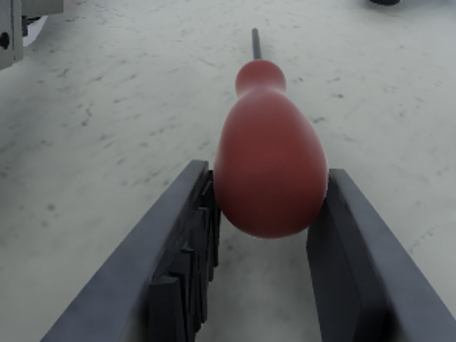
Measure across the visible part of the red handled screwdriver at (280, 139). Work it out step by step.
Physical span: about 2.0 cm
Edge pixels: (224, 124), (324, 152)
Apparent span = sqrt((324 - 224)^2 + (152 - 124)^2) = 104 px
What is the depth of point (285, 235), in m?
0.068
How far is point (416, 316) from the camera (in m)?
0.035
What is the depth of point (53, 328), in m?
0.030
